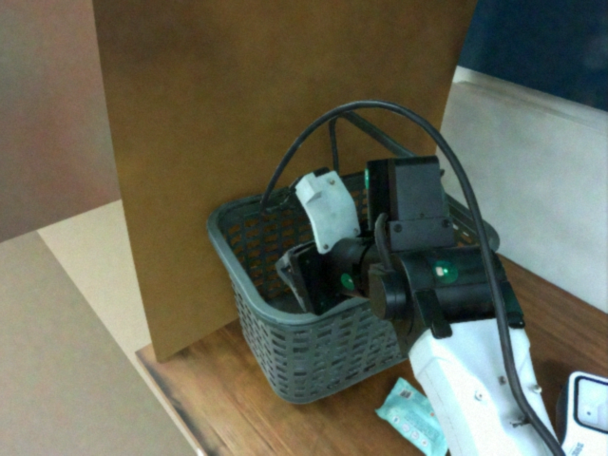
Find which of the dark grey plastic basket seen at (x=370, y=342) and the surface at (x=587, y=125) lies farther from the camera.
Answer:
The surface at (x=587, y=125).
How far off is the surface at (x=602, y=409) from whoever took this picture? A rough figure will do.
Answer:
76 cm.
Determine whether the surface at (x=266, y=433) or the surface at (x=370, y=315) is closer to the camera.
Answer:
The surface at (x=266, y=433).
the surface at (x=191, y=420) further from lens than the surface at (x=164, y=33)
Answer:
Yes.
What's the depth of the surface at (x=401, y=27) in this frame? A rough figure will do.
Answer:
85 cm.
